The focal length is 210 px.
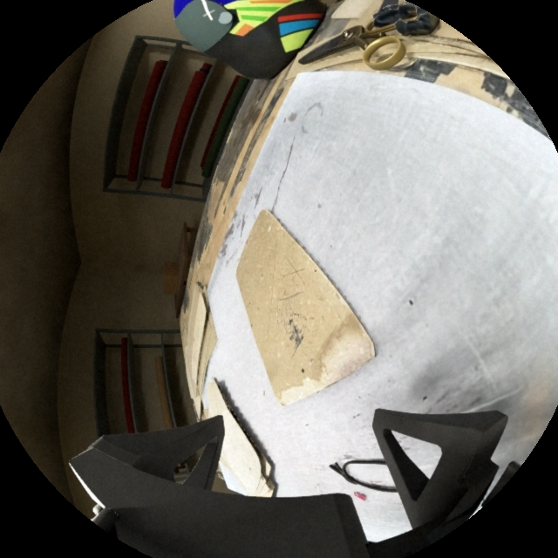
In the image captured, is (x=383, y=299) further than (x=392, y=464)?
Yes

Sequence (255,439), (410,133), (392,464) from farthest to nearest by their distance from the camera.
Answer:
(255,439)
(410,133)
(392,464)

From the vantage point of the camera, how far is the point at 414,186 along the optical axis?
0.360 feet

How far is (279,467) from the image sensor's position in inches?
9.42

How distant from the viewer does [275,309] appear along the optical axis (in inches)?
10.15

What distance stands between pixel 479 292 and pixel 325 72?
11.19 inches

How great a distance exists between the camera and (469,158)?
0.071 m

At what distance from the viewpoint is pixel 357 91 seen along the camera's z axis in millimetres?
135

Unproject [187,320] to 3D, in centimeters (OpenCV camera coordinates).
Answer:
(-43.8, 19.7, 92.8)

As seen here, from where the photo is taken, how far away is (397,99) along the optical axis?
10.2 centimetres

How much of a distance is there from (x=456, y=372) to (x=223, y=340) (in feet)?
1.414

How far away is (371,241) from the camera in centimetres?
14.7

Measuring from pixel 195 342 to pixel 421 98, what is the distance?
73.7 cm

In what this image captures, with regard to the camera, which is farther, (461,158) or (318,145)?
(318,145)

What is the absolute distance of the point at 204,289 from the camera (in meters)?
0.583

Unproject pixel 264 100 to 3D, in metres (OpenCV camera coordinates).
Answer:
(-0.031, -0.389, 0.345)

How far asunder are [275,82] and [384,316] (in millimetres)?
480
